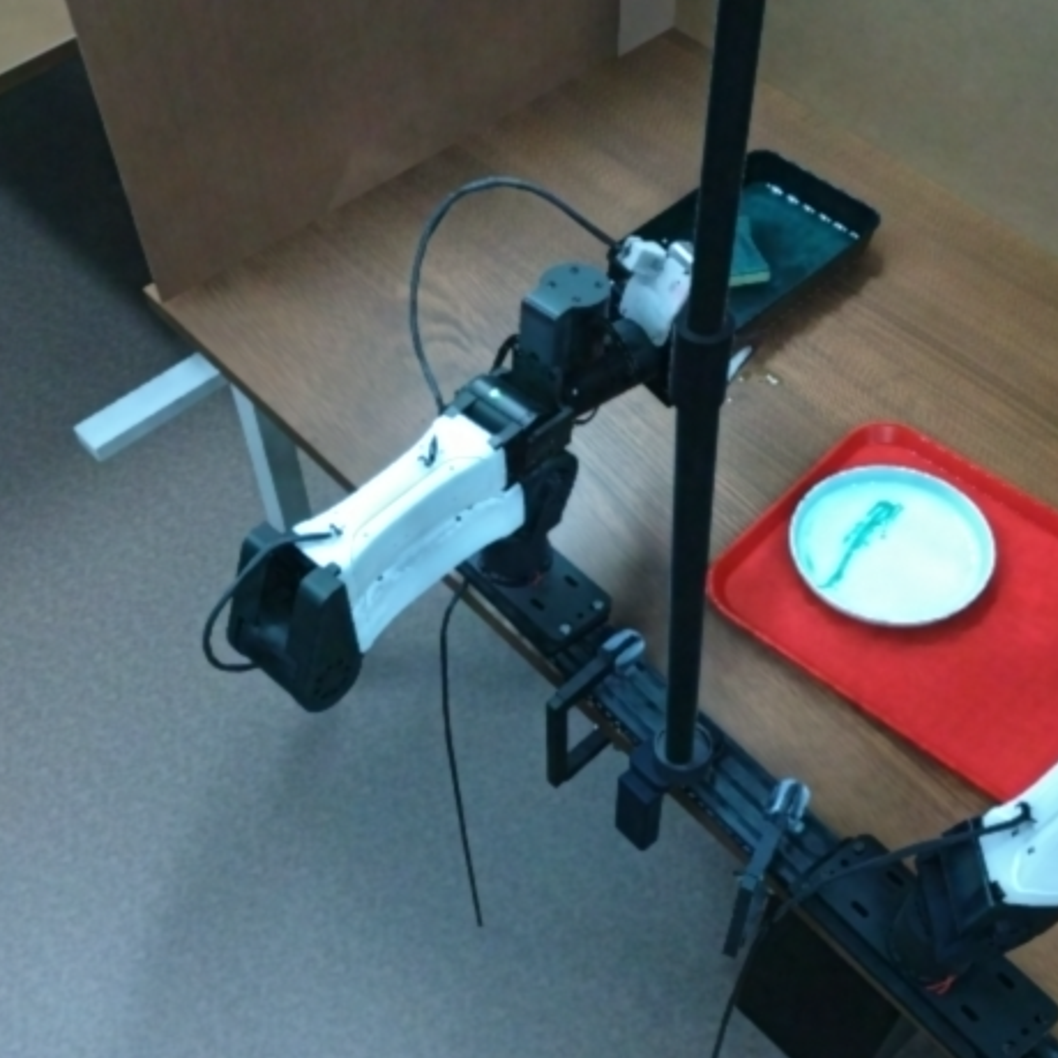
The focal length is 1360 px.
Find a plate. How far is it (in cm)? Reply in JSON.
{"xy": [934, 540], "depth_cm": 128.3}
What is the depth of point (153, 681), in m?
2.145
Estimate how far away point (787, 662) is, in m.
1.228
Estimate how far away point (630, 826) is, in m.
1.191
